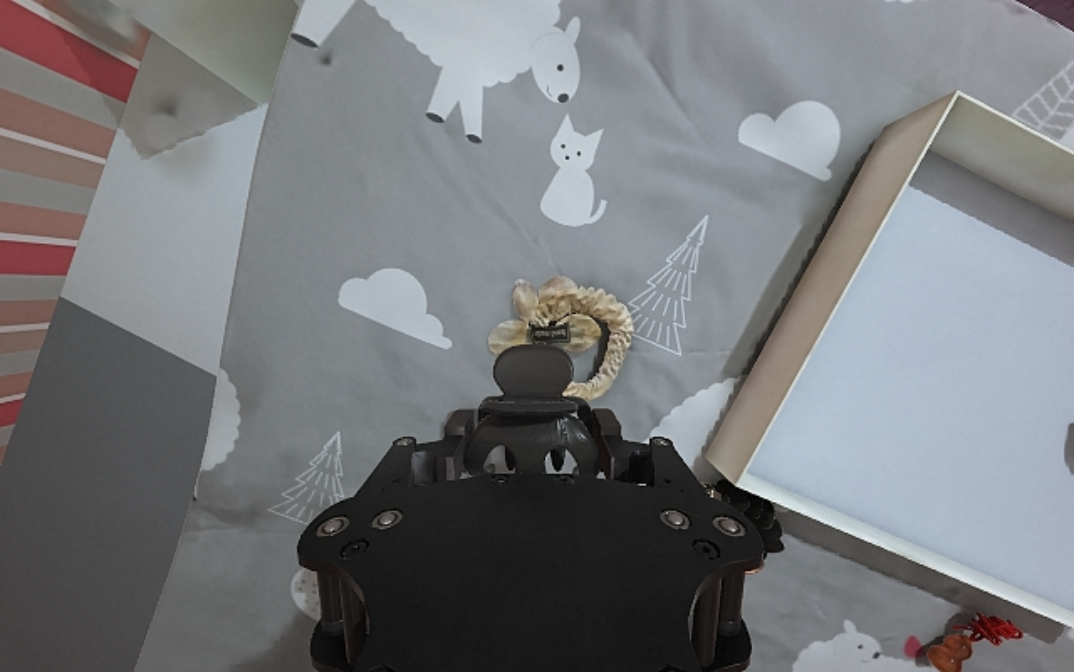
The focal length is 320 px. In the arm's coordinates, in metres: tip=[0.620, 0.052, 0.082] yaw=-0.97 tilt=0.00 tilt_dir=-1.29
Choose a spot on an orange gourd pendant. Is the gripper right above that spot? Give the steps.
Orange gourd pendant: pixel (947, 654)
Where the gripper would land: (534, 375)
Error right in the picture ≈ 0.315 m
Error up in the picture ≈ -0.218 m
Picture right, in the arm's axes = (cos(yaw), sin(yaw)) = (cos(-0.97), sin(-0.97)) = (0.565, -0.825)
Picture up, in the arm's axes = (-sin(yaw), cos(yaw)) = (0.825, 0.565)
Move = error right × picture right + error up × picture up = 0.315 × (0.565, -0.825) + (-0.218) × (0.825, 0.565) = (-0.002, -0.383) m
Goal = tip + move = (0.620, 0.052) + (-0.002, -0.383) = (0.618, -0.331) m
Distance to move = √((-0.002)² + (-0.383)²) = 0.383 m
Lined up (within 0.02 m)? 0.383 ≥ 0.02, so no
